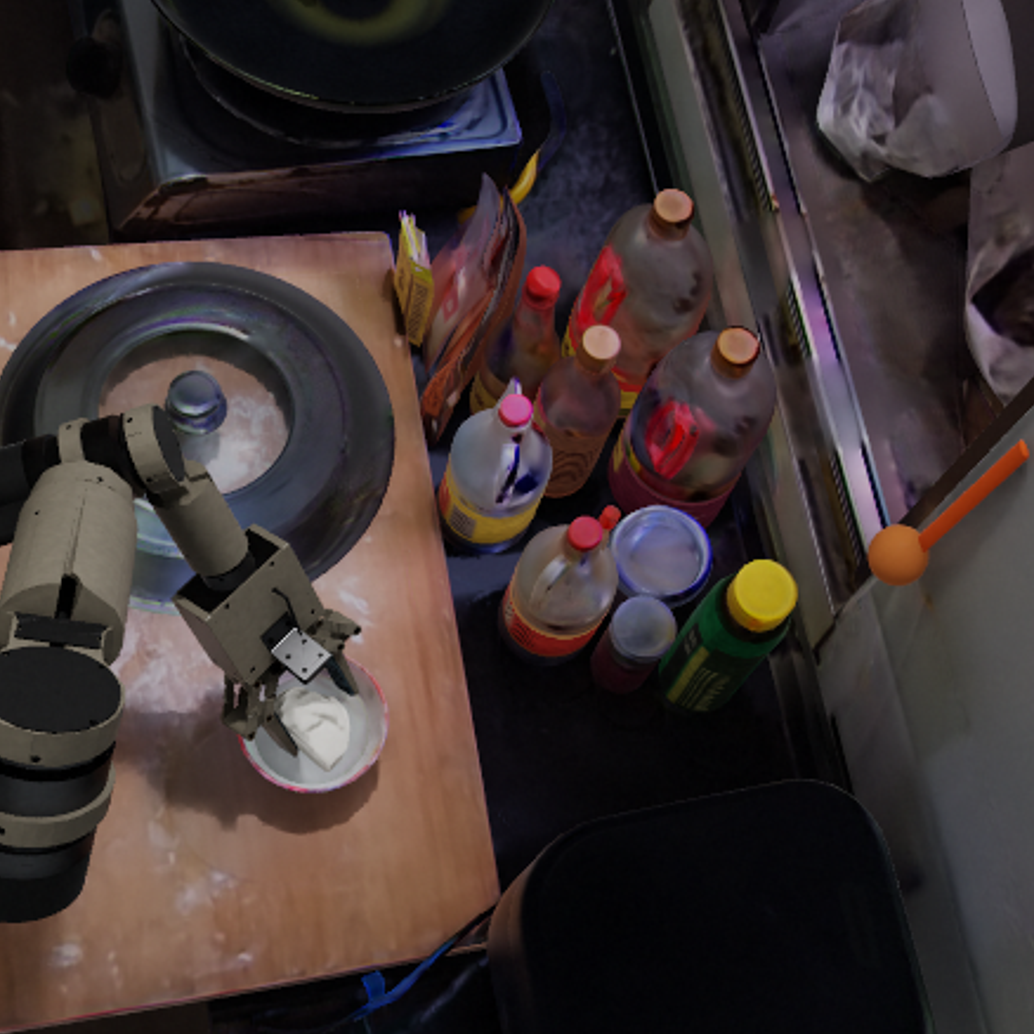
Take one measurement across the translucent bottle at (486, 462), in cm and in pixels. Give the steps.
Physical size ≈ 8.4 cm
Edge pixels: (451, 451), (547, 483)
Size in the image = √((547 − 451)² + (483 − 451)²) = 101 px
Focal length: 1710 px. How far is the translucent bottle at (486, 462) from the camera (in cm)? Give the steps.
Depth = focal length × physical size / size in the image = 1710 × 8.4 / 101 = 142.2 cm
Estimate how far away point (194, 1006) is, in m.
2.068
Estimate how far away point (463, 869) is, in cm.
140.9
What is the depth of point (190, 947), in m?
1.332
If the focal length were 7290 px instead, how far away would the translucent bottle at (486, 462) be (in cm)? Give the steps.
Depth = focal length × physical size / size in the image = 7290 × 8.4 / 101 = 606.3 cm
